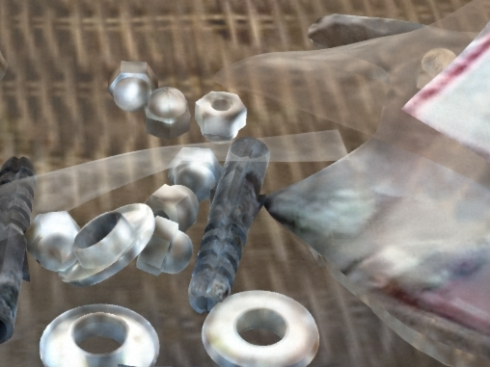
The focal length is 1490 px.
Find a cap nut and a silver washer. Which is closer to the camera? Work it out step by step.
Cap nut: at (216, 107), depth ≈ 36.4 cm
Silver washer: at (91, 245), depth ≈ 32.3 cm
Comparison: 32.3 < 36.4
Answer: silver washer
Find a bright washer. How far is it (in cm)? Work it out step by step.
Position in the image: (243, 315)
Endpoints: (201, 331), (318, 331)
Size in pixels = 318 − 201 = 117 px
True size ≈ 2.4 cm
Distance = focal length × true size / size in pixels = 1490 × 2.4 / 117 = 30.6 cm
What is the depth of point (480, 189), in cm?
34.6
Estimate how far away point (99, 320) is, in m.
0.306
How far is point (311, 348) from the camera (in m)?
0.303
